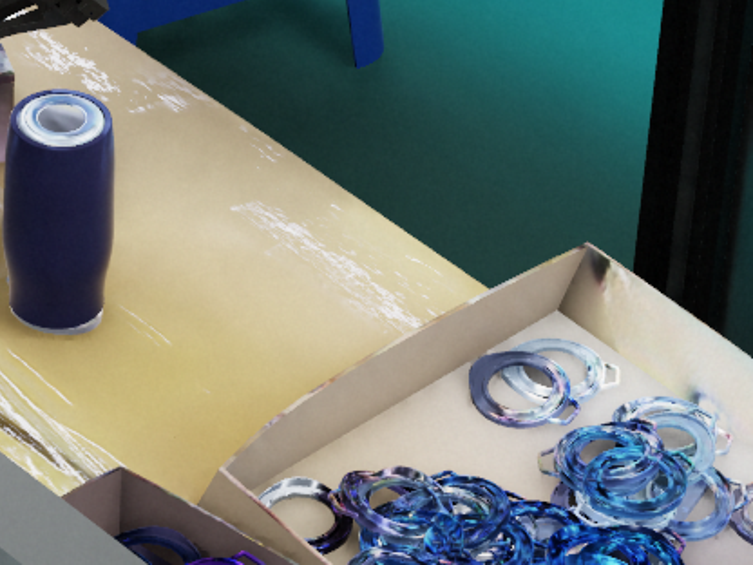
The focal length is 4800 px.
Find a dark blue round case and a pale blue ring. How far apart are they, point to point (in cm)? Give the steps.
Dark blue round case: pixel (38, 259), depth ≈ 340.0 cm
Pale blue ring: pixel (542, 344), depth ≈ 343.5 cm
Gap across the image ≈ 36.5 cm
Depth gap = 343.5 − 340.0 = 3.5 cm
Straight-line distance = √(gap across the image² + depth gap²) = √(36.5² + 3.5²) = 36.7 cm
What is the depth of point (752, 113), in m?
3.876
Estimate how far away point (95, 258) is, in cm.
340.8
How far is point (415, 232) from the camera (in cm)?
473.7
